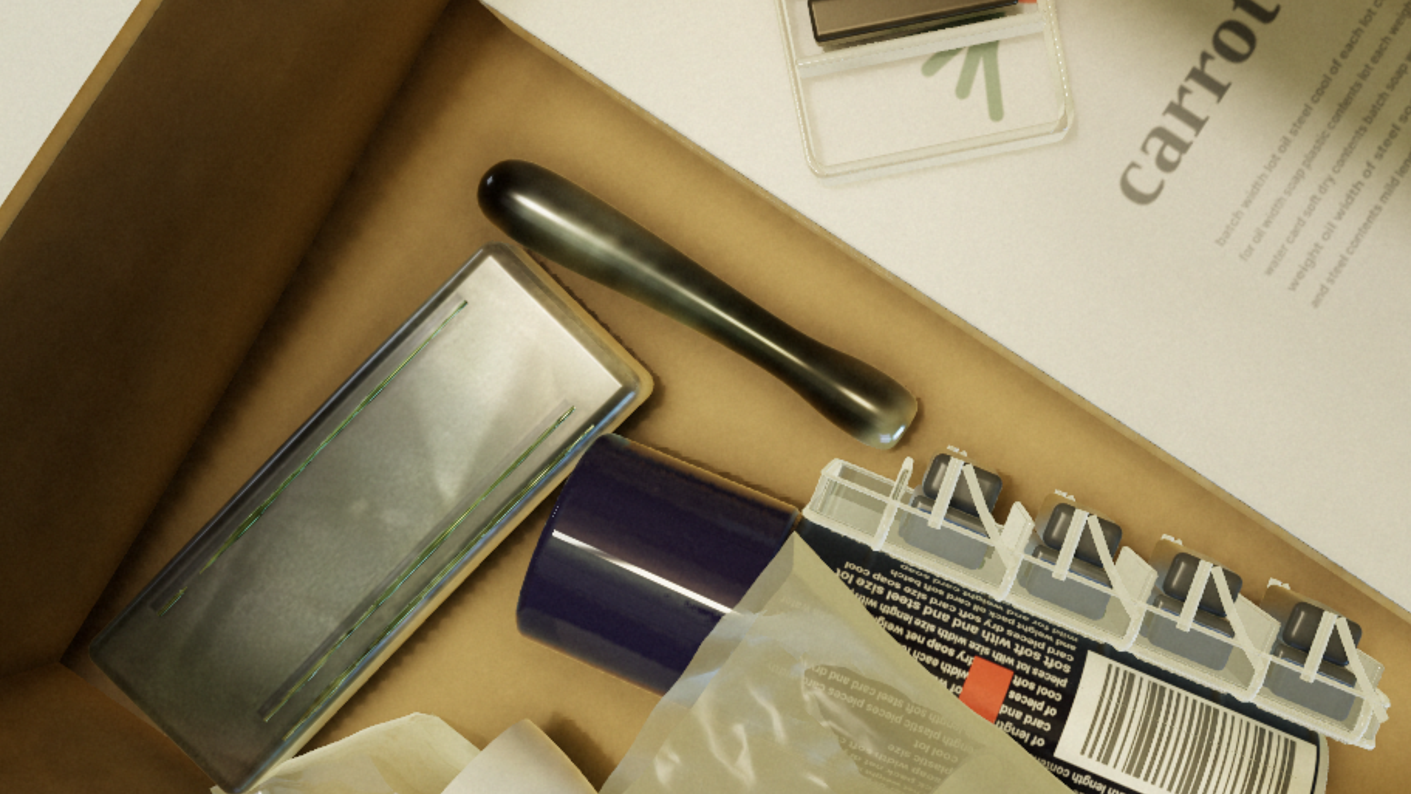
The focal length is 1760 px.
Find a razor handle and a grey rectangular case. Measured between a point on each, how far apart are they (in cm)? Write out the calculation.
Razor handle: at (506, 189), depth: about 27.6 cm
Grey rectangular case: at (508, 421), depth: about 27.2 cm
Offset in the image plane: about 3.6 cm
Depth offset = 27.6 - 27.2 = 0.4 cm
Total distance = sqrt(offset in the image plane^2 + depth offset^2) = sqrt(3.6^2 + 0.4^2) = 3.6 cm
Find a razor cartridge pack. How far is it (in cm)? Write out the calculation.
Location: (1085, 588)
Opposite edges: (829, 463), (1381, 690)
Size in pixels = sqrt((1381 - 829)^2 + (690 - 463)^2) = 597 px
Actual size: about 9.4 cm
Depth = focal length * actual size / size in pixels = 1760 * 9.4 / 597 = 27.7 cm
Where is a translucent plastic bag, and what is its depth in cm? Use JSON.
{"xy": [754, 771], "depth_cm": 22.5}
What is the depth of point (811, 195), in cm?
26.1
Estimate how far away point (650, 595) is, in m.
0.256
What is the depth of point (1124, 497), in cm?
29.2
